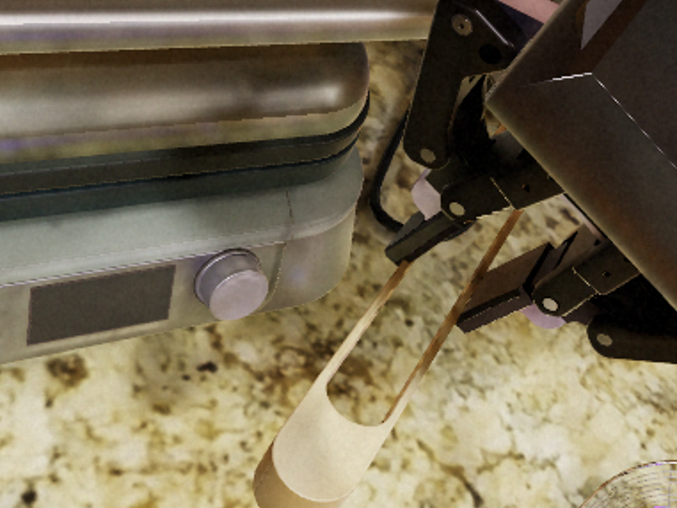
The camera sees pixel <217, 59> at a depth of 49 cm.
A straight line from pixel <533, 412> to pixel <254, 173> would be 21 cm long.
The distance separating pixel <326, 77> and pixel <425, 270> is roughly 17 cm.
